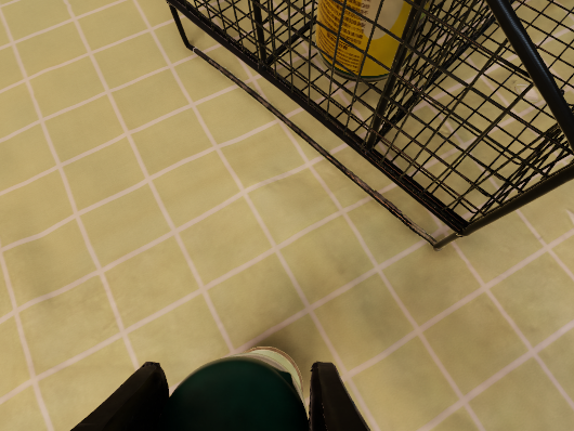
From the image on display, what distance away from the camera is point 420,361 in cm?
18.8

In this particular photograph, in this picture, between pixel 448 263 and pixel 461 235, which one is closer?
pixel 461 235

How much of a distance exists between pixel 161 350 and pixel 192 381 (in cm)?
12.0

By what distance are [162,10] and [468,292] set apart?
295mm

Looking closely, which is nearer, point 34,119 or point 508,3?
point 508,3

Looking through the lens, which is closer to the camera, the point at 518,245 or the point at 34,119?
the point at 518,245

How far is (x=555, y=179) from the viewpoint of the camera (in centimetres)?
10.9

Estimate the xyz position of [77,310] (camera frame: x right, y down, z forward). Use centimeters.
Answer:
(-11.8, 5.3, 19.8)

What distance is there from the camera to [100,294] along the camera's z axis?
202 millimetres

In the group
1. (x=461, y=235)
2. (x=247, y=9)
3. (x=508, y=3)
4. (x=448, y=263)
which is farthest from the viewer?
(x=247, y=9)

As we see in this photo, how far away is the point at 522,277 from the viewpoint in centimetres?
20.2

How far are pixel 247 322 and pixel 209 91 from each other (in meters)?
0.16

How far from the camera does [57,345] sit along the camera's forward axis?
19.1 centimetres

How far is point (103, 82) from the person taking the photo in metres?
0.25

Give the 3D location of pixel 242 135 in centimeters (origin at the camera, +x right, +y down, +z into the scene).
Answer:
(-3.0, -5.3, 23.4)

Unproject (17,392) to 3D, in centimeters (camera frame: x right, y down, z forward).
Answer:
(-13.9, 9.1, 18.3)

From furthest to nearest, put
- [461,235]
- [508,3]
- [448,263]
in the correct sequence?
[448,263] > [461,235] > [508,3]

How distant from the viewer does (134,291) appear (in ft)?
0.66

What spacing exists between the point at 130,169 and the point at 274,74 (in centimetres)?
11.0

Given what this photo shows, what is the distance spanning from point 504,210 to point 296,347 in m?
0.12

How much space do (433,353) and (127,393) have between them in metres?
0.16

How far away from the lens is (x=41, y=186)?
225 millimetres

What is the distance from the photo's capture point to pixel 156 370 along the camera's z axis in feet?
0.28
